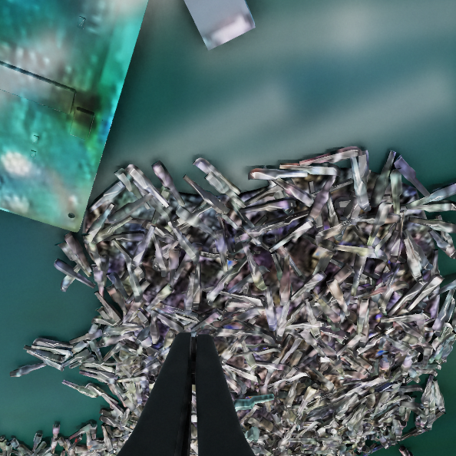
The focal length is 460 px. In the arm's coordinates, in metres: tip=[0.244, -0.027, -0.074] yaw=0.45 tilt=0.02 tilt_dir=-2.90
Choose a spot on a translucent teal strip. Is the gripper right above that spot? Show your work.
Translucent teal strip: at (237, 405)
Where the gripper would land: (197, 291)
Offset right in the picture: about 0.013 m
Offset up in the picture: about -0.043 m
Picture right, in the arm's axes = (cos(yaw), sin(yaw)) = (cos(0.45), sin(0.45)) = (0.900, 0.435)
Picture up, in the arm's axes = (-sin(yaw), cos(yaw)) = (-0.435, 0.900)
Move = offset right * picture right + offset up * picture up = 0.013 * (0.900, 0.435) + (-0.043) * (-0.435, 0.900) = (0.030, -0.033) m
Goal = tip + move = (0.244, -0.027) + (0.030, -0.033) = (0.274, -0.060) m
Distance to move = sqrt(0.030^2 + (-0.033)^2) = 0.045 m
Lined up (within 0.02 m)? 0.045 >= 0.02, so no
